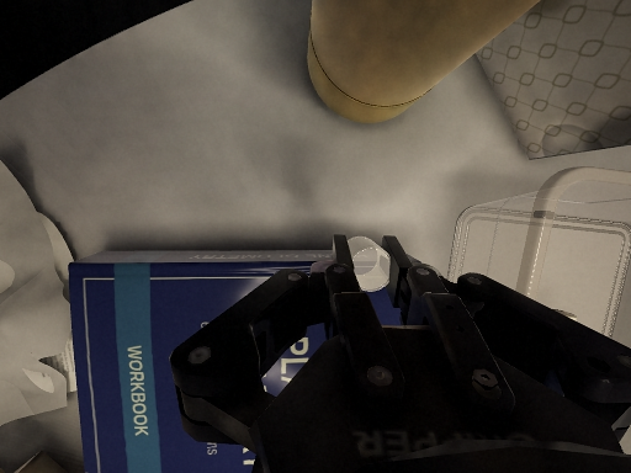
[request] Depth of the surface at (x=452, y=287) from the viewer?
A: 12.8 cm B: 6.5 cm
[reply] A
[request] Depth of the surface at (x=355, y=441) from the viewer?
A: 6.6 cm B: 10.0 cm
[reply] A
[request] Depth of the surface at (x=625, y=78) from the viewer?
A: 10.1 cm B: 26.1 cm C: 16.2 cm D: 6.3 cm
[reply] C
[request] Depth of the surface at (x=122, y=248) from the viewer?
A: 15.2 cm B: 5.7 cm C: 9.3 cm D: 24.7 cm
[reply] D
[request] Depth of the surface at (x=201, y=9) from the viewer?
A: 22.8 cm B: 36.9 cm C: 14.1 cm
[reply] A
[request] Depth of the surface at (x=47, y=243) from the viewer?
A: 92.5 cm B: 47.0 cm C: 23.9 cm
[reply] C
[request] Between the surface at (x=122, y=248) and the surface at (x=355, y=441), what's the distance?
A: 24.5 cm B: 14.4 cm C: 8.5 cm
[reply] A
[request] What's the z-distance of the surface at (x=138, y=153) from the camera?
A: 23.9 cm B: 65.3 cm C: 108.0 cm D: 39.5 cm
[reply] A
